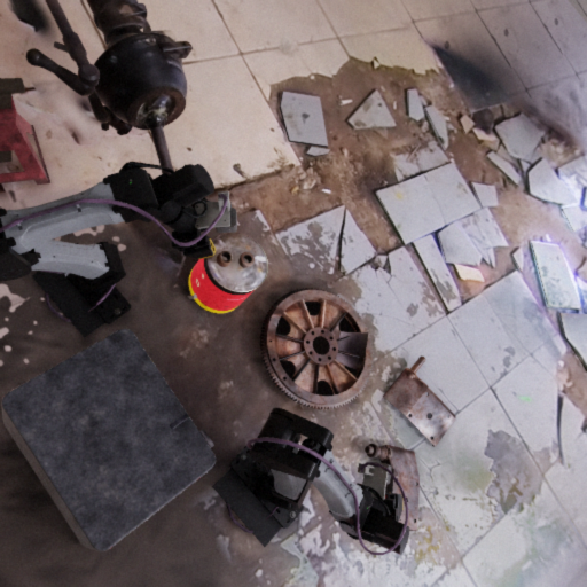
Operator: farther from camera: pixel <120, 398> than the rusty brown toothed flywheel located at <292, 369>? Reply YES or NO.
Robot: NO.
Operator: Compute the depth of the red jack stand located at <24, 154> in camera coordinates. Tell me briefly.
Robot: It's 127.0 centimeters away.
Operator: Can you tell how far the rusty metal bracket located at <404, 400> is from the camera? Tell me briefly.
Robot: The rusty metal bracket located at <404, 400> sits about 154.5 centimeters away.
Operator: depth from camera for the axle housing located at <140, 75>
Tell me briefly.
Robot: Its depth is about 113.1 centimeters.
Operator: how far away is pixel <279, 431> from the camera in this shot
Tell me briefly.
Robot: The camera is 100.6 centimeters from pixel <279, 431>.
